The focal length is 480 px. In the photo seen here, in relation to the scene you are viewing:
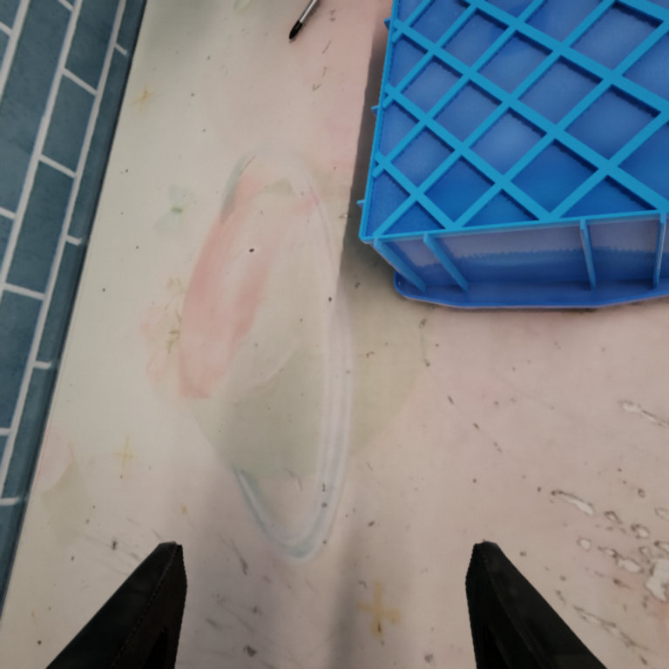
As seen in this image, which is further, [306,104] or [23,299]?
[23,299]

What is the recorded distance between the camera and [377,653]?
0.735 ft

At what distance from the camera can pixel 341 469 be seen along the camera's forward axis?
0.837ft

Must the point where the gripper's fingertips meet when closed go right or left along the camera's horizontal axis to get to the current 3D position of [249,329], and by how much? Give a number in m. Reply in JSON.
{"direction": "left", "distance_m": 0.054}

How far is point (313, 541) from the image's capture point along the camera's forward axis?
0.835 feet

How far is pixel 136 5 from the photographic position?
1.706 feet

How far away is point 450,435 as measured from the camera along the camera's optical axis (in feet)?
0.751

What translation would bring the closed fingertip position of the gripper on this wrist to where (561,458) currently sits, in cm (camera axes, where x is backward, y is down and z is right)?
(-10.7, 0.7, 9.8)

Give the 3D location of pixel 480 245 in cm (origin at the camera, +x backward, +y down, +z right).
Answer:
(-19.5, -3.7, 6.0)

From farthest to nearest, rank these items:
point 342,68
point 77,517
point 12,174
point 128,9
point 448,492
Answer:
point 128,9, point 12,174, point 77,517, point 342,68, point 448,492

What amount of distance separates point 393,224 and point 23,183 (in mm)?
390

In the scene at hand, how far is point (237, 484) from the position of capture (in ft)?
0.949

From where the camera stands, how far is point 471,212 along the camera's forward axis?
18.4 cm

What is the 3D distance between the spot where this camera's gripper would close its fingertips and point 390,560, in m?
0.152

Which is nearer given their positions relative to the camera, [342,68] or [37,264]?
[342,68]

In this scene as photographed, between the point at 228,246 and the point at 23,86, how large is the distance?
271 millimetres

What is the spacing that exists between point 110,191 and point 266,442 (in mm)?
303

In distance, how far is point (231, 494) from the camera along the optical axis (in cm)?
29.0

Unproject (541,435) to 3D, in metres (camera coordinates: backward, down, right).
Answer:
(-0.209, 0.044, 0.091)

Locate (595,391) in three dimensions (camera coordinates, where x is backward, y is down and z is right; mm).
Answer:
(-202, 24, 111)

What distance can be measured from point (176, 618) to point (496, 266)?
0.181 meters

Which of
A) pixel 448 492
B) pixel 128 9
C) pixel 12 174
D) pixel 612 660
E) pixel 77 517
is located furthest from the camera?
pixel 128 9

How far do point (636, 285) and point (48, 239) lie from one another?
1.552 ft

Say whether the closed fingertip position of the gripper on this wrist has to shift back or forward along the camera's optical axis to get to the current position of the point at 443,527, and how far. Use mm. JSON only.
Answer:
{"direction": "forward", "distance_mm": 126}

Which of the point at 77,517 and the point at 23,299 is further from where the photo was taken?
the point at 23,299

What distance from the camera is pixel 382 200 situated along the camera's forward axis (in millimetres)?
210

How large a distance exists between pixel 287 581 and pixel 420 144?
230mm
